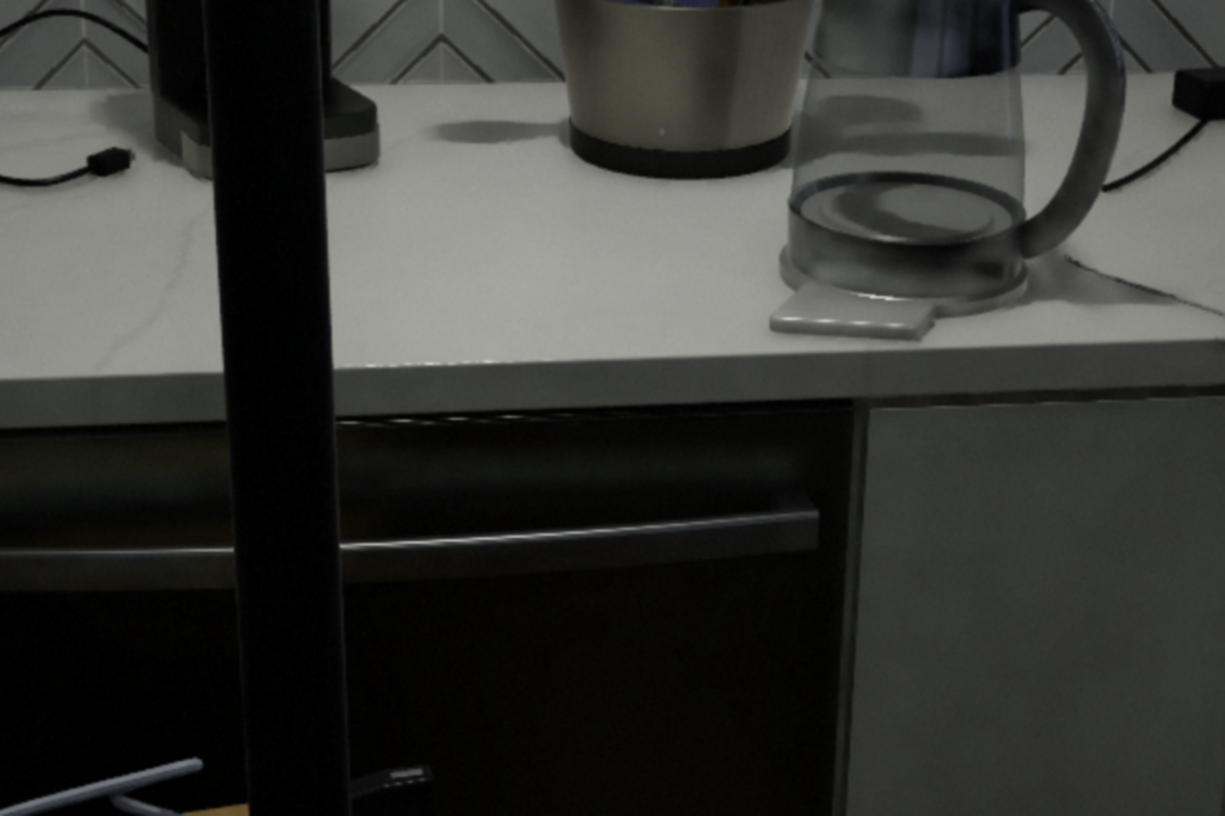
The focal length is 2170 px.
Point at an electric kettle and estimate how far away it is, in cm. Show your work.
Pixel: (892, 169)
Edge pixels: (814, 33), (1126, 83)
Size in pixels = sqrt((1126 - 814)**2 + (83 - 33)**2) = 316 px
Real size ~ 19.6 cm
Distance = focal length * real size / size in pixels = 2170 * 19.6 / 316 = 134.6 cm
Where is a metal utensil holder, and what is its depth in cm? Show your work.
Pixel: (693, 83)
Edge pixels: (563, 64), (800, 74)
Size in pixels = sqrt((800 - 563)**2 + (74 - 64)**2) = 237 px
Real size ~ 18.0 cm
Distance = focal length * real size / size in pixels = 2170 * 18.0 / 237 = 164.8 cm
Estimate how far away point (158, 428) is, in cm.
128.8
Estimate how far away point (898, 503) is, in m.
1.376
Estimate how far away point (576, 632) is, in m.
1.369
